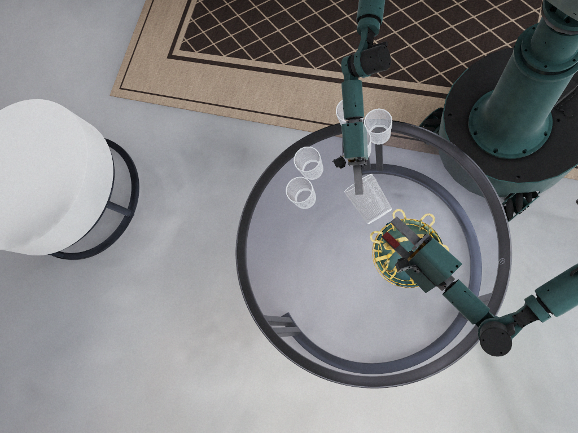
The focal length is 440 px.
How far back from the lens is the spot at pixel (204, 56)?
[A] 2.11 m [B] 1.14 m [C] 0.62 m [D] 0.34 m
A
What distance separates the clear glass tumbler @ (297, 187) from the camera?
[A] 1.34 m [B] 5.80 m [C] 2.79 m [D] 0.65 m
A
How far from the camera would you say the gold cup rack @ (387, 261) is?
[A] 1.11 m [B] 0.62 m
A
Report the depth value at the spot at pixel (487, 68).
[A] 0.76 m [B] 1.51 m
B
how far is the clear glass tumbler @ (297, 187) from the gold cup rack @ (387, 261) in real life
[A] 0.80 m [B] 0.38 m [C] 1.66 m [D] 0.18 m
B
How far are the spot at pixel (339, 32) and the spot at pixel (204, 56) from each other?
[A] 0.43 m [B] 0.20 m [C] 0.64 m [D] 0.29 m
C
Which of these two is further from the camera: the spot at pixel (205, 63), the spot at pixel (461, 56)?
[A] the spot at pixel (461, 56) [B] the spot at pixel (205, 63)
B
